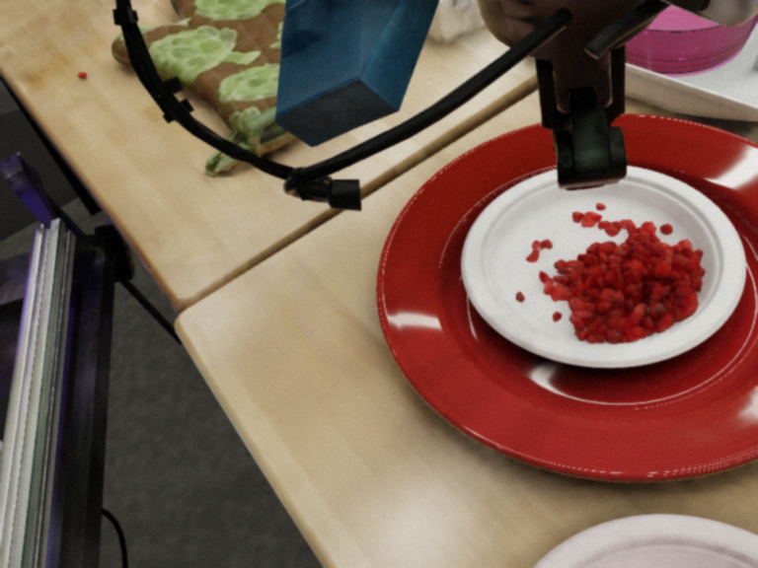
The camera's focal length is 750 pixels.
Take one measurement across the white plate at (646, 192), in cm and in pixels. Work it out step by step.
Real size ≈ 15.3 cm
Edge pixels: (462, 275), (745, 260)
Size in pixels = √((745 - 462)² + (275 - 260)²) = 283 px
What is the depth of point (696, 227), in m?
0.431
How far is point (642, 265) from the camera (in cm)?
41.6
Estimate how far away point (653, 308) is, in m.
0.398
